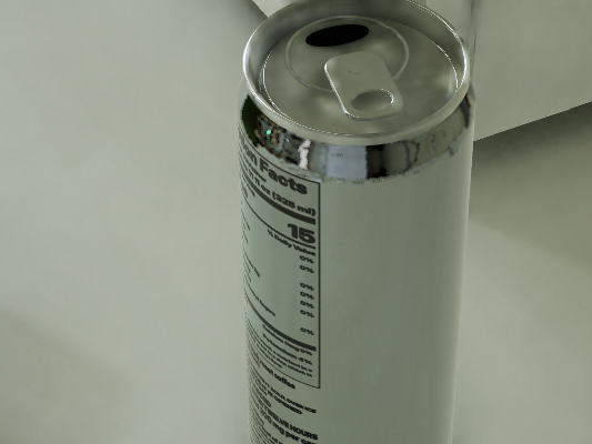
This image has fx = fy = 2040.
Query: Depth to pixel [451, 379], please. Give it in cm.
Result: About 54.3 centimeters
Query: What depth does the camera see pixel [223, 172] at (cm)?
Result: About 68.2 centimeters
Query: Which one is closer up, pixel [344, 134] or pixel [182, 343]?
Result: Pixel [344, 134]
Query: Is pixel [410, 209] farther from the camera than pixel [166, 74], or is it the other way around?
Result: Pixel [166, 74]
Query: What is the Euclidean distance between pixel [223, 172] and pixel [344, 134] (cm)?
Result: About 22.3 centimeters
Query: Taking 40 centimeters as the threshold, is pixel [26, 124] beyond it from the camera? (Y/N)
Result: Y
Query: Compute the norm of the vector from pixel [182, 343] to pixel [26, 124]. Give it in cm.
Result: About 11.6 centimeters
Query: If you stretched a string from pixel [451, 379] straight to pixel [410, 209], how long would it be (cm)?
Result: About 8.0 centimeters
